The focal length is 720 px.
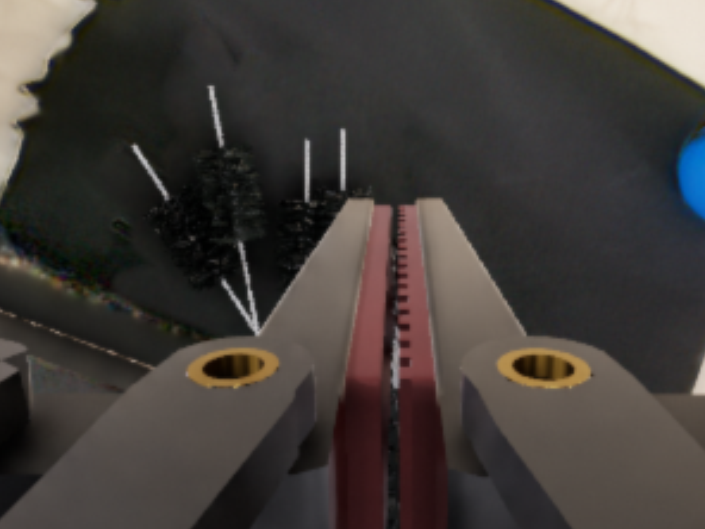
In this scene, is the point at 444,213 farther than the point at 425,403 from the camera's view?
Yes

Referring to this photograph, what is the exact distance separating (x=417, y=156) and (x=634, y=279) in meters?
0.119

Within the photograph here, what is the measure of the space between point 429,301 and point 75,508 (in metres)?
0.046

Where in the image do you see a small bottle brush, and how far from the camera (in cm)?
(191, 225), 30.3 cm

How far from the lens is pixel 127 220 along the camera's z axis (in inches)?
12.09

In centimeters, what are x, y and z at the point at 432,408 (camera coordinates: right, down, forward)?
(0.7, 1.2, 5.9)

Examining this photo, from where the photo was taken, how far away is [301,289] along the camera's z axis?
0.259ft

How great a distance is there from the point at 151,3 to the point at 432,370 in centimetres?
28.2

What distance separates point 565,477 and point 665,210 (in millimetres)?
332

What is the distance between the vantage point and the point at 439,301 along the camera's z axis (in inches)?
2.92

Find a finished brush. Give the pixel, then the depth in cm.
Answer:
(296, 256), 30.0 cm

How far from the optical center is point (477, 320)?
0.226 feet

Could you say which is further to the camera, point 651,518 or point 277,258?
point 277,258

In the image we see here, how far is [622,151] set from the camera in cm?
32.9

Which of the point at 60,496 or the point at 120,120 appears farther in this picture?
the point at 120,120

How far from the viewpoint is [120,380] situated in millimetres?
285

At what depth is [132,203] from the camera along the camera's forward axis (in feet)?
1.006

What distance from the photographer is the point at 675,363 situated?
0.342 metres

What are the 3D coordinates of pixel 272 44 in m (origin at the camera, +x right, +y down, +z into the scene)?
(-0.034, -0.096, 0.307)
